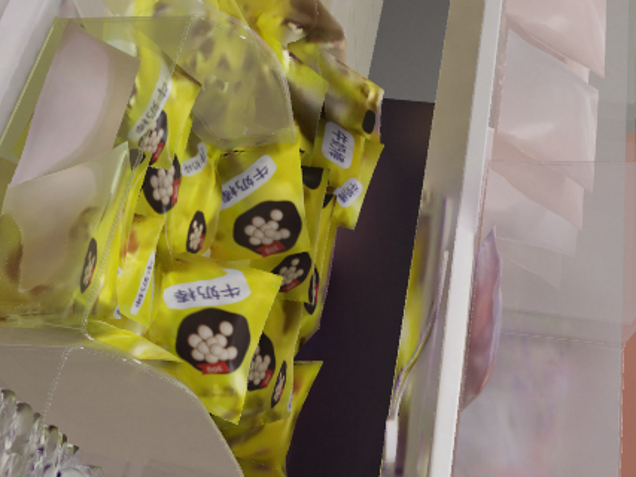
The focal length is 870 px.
Estimate the true distance between the surface at x=404, y=181 and the surface at x=270, y=26. I need it in cm. Answer: Somewhere around 39.7 cm.
does the yellow bag seen at x=255, y=190 sit further than 30 cm away from the lens Answer: yep
Depth to the surface at x=350, y=453, please. I need it in cm. Answer: It's about 92.8 cm away.
the surface at x=270, y=26 or the surface at x=221, y=216 nearer to camera Answer: Pretty sure it's the surface at x=221, y=216.
distance from the yellow bag seen at x=255, y=190 to the surface at x=221, y=216 in cm? Answer: approx 3.4 cm
How far back is the surface at x=404, y=181 relative to the surface at x=131, y=294, as seen by the camera in cm? Answer: by 56.7 cm
